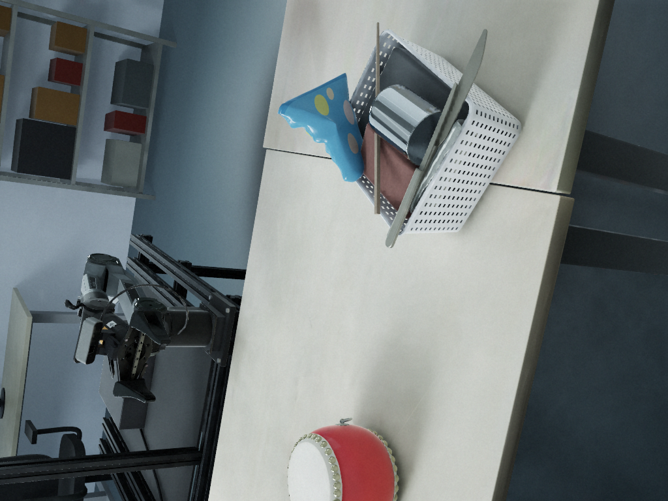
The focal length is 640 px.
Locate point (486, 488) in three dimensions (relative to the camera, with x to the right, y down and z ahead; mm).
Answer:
(170, 265, 709)

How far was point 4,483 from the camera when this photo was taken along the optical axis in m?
1.20

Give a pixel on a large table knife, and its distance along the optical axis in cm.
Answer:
[462, 94], 64.8 cm

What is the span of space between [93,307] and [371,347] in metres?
0.57

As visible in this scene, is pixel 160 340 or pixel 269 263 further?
pixel 269 263

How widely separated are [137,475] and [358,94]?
135.2cm

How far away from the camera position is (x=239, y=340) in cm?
126.5

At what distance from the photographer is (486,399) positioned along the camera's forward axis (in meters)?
0.72

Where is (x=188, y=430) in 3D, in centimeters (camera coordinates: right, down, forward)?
(-33.9, 41.9, 147.7)

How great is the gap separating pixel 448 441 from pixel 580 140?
0.38m

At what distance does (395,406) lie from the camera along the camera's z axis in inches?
33.45

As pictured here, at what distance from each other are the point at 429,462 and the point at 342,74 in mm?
504

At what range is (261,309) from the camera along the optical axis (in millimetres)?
1196

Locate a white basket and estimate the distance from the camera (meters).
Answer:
[507,115], 0.714 meters

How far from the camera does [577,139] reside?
0.66 meters

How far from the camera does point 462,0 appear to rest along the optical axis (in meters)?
0.80

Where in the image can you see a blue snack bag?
(320, 117)

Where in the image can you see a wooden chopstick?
(377, 162)

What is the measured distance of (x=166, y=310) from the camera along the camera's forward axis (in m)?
1.21

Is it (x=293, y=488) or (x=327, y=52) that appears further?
(x=327, y=52)

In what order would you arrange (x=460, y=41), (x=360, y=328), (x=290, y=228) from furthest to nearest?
(x=290, y=228) → (x=360, y=328) → (x=460, y=41)
